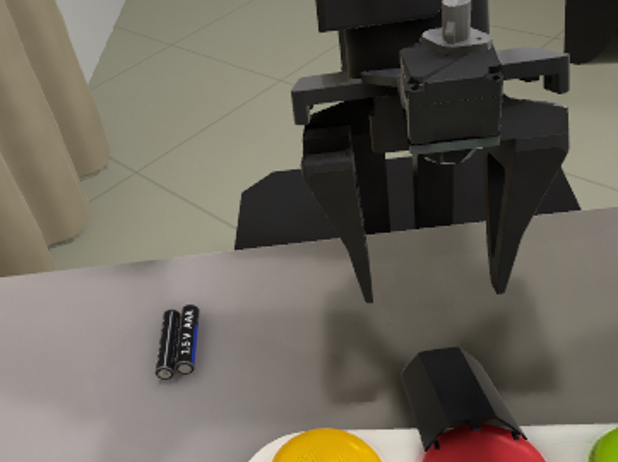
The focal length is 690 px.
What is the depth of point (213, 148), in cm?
203.1
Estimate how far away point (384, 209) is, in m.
1.047
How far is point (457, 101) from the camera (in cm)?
18.7
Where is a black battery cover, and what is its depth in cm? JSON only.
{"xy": [451, 379], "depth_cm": 30.2}
